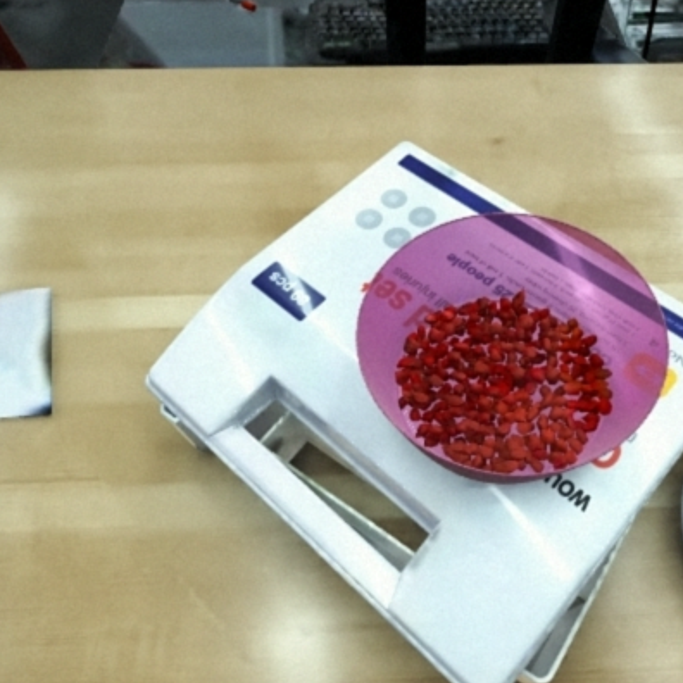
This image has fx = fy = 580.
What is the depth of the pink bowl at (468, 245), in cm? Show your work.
Real size ≈ 12.1 cm
Edges: (409, 241), (616, 448)
Size in pixels = √((616 - 409)² + (448 - 241)²) = 293 px
Depth = focal length × real size / size in pixels = 580 × 12.1 / 293 = 24.0 cm
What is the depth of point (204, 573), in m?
0.29
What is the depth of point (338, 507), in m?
0.28
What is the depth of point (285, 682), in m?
0.27
